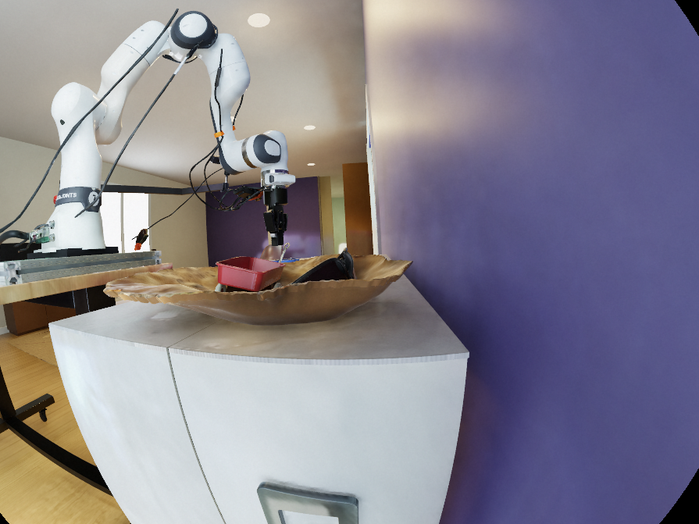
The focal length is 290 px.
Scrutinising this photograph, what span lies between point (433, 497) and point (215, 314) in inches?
10.00

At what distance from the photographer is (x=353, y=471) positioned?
18.7 cm

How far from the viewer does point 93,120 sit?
417 millimetres

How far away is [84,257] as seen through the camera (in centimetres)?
42.2

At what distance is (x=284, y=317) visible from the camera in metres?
0.239

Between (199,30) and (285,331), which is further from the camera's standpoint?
(199,30)

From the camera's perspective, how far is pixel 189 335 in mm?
226

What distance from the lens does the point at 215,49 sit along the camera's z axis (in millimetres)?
549

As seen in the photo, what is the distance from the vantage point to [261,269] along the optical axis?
1.107 ft

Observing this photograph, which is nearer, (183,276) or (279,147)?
(183,276)

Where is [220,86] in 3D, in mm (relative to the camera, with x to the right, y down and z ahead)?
(-333, -459, 613)

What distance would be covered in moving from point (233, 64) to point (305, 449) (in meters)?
0.806

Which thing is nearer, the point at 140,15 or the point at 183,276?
the point at 183,276

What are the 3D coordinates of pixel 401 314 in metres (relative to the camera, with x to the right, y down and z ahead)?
(0.052, 0.052, 0.282)

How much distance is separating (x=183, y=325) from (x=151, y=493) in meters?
0.237

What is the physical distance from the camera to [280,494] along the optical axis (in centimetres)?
18.0

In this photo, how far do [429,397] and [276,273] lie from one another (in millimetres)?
199
